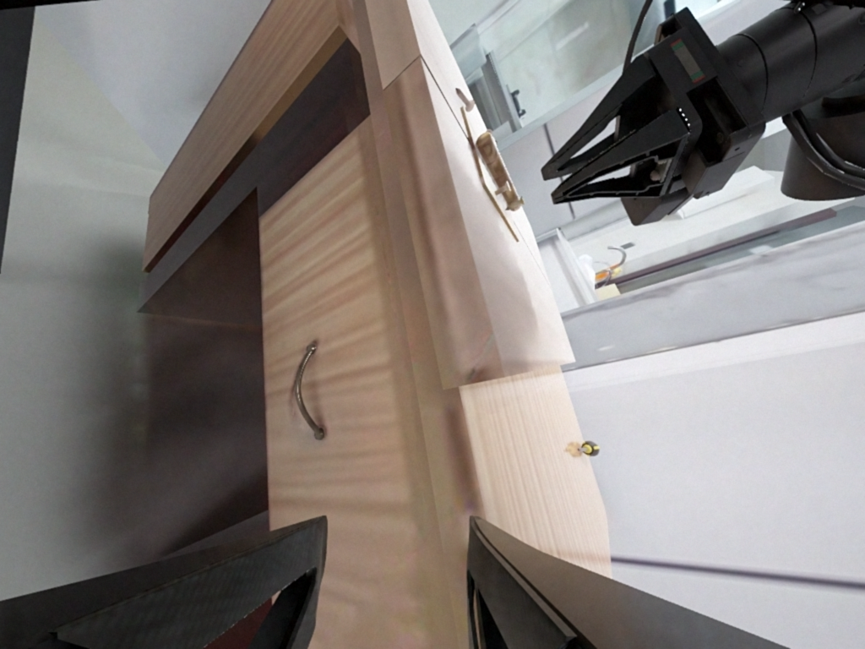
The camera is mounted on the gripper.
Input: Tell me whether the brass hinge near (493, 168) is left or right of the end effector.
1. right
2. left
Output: 1.
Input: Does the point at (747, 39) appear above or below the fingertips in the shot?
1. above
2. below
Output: 1.
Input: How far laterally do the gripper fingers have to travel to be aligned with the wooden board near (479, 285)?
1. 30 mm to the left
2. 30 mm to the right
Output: 2.
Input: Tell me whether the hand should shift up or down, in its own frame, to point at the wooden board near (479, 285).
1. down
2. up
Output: 2.
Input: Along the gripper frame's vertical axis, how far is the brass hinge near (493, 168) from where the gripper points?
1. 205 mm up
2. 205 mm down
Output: 1.
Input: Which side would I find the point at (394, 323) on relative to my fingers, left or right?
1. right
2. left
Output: 2.
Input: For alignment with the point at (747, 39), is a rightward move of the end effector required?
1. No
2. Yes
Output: 2.
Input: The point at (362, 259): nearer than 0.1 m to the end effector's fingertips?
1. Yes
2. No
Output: 2.
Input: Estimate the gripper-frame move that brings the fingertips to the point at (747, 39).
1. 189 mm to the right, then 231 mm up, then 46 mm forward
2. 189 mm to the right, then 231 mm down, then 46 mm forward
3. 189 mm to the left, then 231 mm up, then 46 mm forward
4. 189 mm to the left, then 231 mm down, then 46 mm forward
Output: 1.
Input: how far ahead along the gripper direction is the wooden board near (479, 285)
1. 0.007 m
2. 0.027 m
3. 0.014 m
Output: 2.
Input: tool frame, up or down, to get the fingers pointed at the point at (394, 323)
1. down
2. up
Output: 2.
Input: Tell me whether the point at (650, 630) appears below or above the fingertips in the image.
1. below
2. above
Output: 1.
